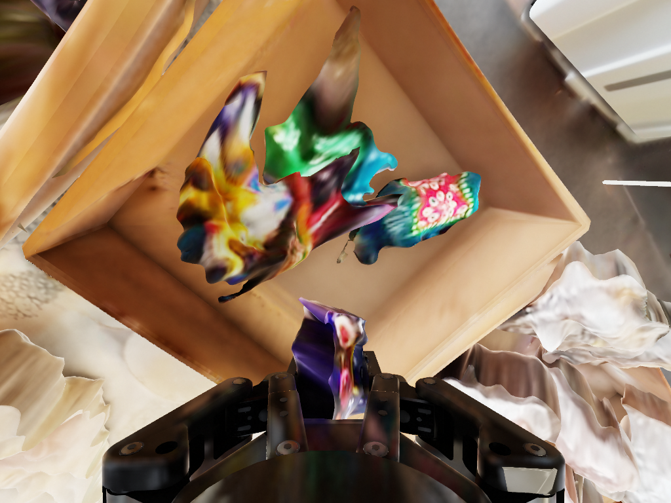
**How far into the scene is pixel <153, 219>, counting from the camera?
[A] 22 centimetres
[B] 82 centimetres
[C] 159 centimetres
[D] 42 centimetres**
[A]

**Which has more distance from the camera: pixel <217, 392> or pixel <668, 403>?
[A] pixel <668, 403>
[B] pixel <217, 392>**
[A]

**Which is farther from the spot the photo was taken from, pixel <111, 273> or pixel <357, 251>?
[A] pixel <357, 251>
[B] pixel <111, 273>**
[A]

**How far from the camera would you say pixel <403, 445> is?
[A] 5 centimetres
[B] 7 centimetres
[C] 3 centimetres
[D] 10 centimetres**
[D]

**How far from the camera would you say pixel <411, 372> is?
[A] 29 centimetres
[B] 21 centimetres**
[B]

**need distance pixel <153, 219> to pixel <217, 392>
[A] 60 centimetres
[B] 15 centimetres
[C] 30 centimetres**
[B]

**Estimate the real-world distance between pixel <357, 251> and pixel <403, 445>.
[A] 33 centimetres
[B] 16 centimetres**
[B]

